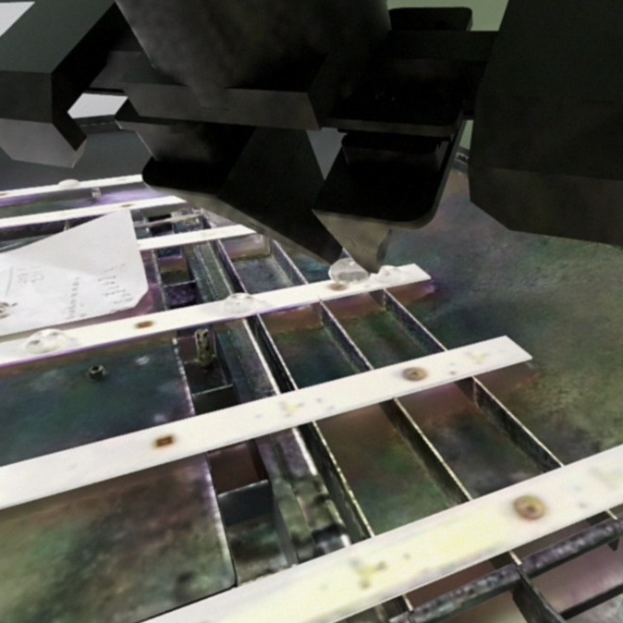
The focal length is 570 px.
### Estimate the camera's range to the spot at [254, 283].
roughly 0.314m

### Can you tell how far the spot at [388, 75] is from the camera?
roughly 0.123m

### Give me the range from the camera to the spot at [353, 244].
roughly 0.164m

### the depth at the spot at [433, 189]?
roughly 0.131m

